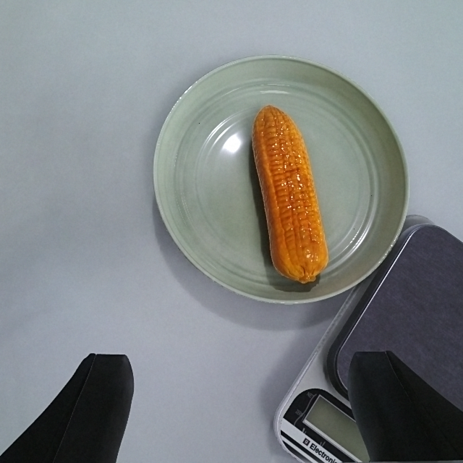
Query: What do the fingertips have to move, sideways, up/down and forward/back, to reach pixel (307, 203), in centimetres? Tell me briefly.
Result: Estimate: 4.9 cm right, 0.9 cm up and 15.8 cm forward.
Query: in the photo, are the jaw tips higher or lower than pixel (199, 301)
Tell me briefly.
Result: In the photo, the jaw tips appear lower than pixel (199, 301).
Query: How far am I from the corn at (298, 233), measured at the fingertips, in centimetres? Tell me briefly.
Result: It's 15.2 cm.
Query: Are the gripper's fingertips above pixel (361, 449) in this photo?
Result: Yes.
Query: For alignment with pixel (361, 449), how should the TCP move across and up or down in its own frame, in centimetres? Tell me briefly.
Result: It's 8.5 cm right and 14.6 cm down.
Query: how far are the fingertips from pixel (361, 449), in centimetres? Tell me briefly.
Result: About 19.3 cm.
